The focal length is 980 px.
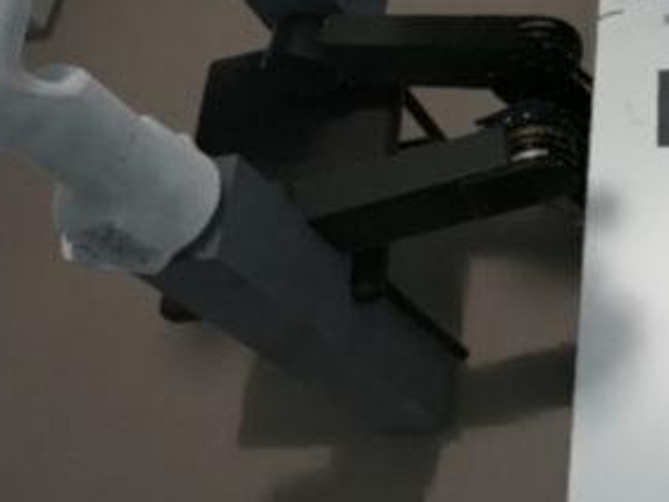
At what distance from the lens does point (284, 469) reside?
186.0cm

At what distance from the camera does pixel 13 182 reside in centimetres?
260.4

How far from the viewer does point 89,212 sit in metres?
1.14

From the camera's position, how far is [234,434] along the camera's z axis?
194.7 centimetres

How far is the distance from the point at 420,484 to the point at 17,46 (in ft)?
3.50

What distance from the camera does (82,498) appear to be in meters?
2.06

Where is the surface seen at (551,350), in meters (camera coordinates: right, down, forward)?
(0.382, 0.175, 1.705)

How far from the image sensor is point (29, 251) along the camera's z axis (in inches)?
96.77

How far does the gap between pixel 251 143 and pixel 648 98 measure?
83.5cm

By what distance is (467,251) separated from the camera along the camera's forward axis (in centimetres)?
187.3

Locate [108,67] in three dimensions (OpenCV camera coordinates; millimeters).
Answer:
(-585, -481, 2631)

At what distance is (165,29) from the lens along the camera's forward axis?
2592 mm

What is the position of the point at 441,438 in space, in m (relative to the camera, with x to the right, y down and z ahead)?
(0.191, 0.331, 1.734)

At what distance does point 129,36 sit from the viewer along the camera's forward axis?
2647mm
